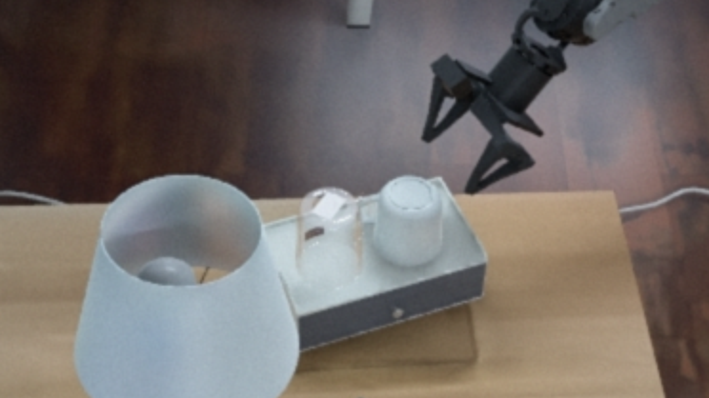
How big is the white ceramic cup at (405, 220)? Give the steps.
True size ~ 10.1 cm
Endpoints: (405, 177), (405, 266)
Apparent size = 266 - 177 = 89 px
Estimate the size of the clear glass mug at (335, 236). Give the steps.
True size ~ 11.4 cm
Endpoints: (333, 289), (338, 188)
Apparent size = sqrt((338 - 333)**2 + (289 - 188)**2) = 101 px
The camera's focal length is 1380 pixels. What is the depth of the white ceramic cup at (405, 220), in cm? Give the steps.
Distance = focal length * true size / apparent size = 1380 * 10.1 / 89 = 156.6 cm
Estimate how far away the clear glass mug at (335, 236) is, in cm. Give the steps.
Distance = focal length * true size / apparent size = 1380 * 11.4 / 101 = 155.8 cm
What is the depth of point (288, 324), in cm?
129.8
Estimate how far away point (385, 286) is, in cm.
155.3
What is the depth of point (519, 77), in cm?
146.4
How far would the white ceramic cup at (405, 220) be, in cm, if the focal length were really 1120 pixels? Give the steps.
Distance = focal length * true size / apparent size = 1120 * 10.1 / 89 = 127.1 cm
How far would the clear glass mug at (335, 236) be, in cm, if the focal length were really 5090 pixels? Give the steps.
Distance = focal length * true size / apparent size = 5090 * 11.4 / 101 = 574.5 cm
